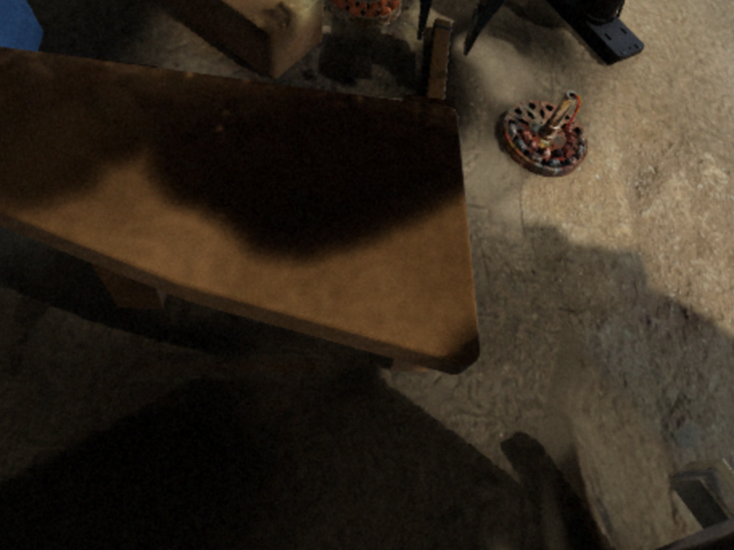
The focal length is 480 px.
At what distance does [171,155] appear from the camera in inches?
11.70

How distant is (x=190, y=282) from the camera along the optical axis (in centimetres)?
26.4

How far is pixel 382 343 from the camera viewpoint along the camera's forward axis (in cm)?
26.5

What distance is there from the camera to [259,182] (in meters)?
0.30

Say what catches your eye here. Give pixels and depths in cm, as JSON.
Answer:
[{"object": "rusty slotted disc", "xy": [564, 137], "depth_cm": 66.9}]

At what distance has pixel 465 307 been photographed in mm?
275

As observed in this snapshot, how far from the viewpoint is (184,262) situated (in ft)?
0.88

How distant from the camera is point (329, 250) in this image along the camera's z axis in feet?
0.92

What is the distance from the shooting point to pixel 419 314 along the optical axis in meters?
0.27
